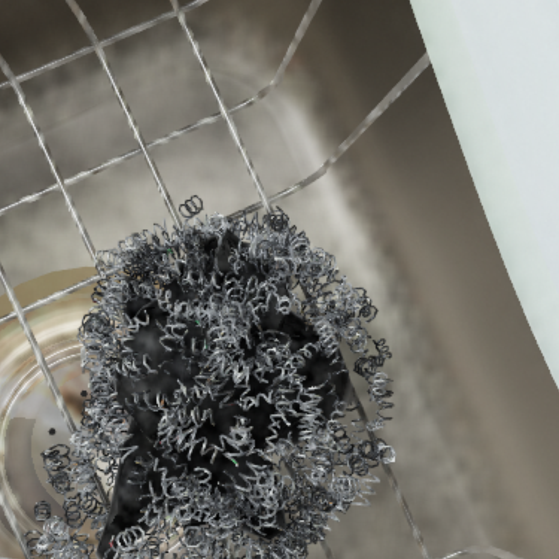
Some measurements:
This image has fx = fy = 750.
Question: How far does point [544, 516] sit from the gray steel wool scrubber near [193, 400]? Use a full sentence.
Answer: The vector from the gray steel wool scrubber near [193, 400] to point [544, 516] has a length of 0.136 meters.

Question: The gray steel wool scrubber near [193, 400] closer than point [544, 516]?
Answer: Yes.

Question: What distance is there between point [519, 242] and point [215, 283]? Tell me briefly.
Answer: The 3D distance between point [519, 242] and point [215, 283] comes to 0.104 meters.

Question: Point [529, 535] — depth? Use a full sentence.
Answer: Seen from the camera, point [529, 535] lies at a depth of 0.247 meters.

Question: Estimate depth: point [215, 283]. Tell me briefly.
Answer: The image puts point [215, 283] at a depth of 0.171 meters.

